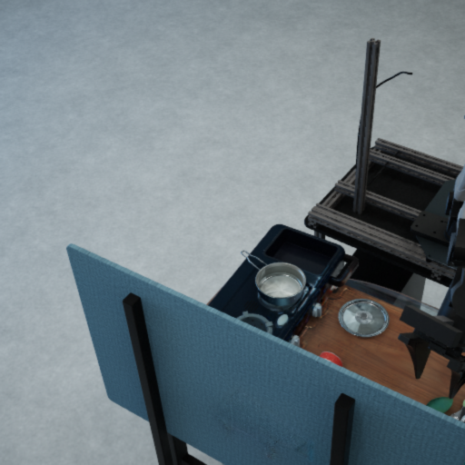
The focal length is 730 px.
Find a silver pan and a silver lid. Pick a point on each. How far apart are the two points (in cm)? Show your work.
Silver pan: at (291, 282), depth ≈ 145.4 cm
Silver lid: at (367, 318), depth ≈ 144.1 cm
Gap in the image plane ≈ 16.4 cm
Depth gap = 145.4 - 144.1 = 1.3 cm
Distance = √(gap in the image plane² + depth gap²) = √(16.4² + 1.3²) = 16.5 cm
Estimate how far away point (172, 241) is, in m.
2.652
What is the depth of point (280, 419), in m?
1.141
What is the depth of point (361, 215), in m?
1.689
